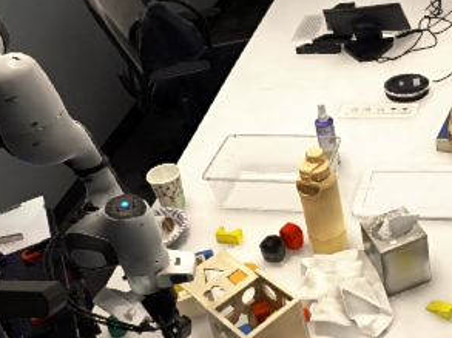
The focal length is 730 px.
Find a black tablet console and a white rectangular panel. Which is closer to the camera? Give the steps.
Black tablet console: at (357, 19), depth: about 244.0 cm
White rectangular panel: at (438, 204), depth: about 178.2 cm
Comparison: 178.2 < 244.0
Answer: white rectangular panel
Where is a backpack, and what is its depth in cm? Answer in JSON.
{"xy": [178, 34], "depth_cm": 304.7}
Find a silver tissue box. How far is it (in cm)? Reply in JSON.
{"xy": [408, 255], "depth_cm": 152.9}
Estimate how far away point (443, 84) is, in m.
2.258
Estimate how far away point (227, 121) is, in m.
2.301
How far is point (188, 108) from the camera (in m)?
2.962
